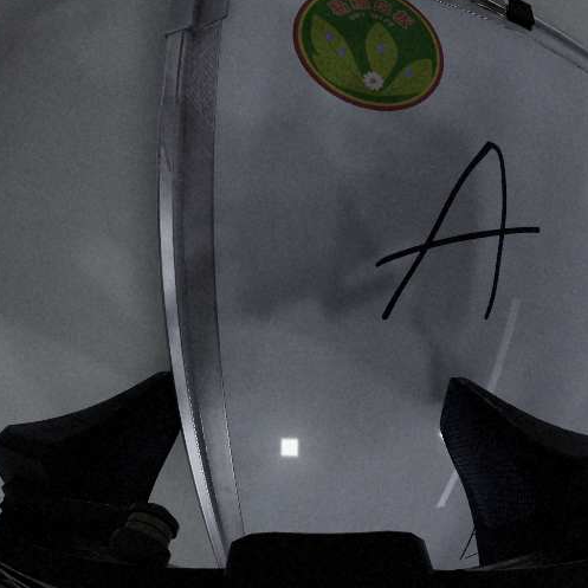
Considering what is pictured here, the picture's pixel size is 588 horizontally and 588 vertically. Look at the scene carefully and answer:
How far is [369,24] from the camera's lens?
0.087m

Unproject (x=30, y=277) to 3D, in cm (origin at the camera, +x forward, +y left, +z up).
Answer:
(11.2, 11.3, 0.8)

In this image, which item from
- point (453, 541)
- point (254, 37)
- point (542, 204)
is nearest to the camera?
point (254, 37)

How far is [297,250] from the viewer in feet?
0.338

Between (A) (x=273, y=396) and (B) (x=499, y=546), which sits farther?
(A) (x=273, y=396)

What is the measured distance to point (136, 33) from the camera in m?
0.095

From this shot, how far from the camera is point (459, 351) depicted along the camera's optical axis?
11.8 centimetres

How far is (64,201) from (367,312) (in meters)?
0.124

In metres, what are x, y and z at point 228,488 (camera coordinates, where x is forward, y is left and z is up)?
(0.121, 0.028, -0.081)

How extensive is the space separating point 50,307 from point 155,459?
7.8cm

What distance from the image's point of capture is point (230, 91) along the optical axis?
0.089m

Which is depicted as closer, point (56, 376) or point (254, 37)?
point (254, 37)

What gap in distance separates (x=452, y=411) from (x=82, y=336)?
14.9 cm

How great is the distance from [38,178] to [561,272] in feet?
0.753

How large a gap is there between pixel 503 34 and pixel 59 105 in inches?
7.31

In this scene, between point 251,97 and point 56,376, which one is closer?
point 251,97

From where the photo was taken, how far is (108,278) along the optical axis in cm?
11.6

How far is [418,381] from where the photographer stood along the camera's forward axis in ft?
0.390

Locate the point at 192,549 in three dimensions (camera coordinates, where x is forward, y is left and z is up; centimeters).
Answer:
(15.3, 6.3, -15.3)

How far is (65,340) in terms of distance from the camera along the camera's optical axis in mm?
119

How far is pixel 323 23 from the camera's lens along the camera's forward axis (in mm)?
86

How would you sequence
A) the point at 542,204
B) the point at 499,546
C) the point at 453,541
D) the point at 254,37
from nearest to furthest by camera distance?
the point at 499,546, the point at 254,37, the point at 542,204, the point at 453,541

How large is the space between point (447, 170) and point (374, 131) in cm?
2.9
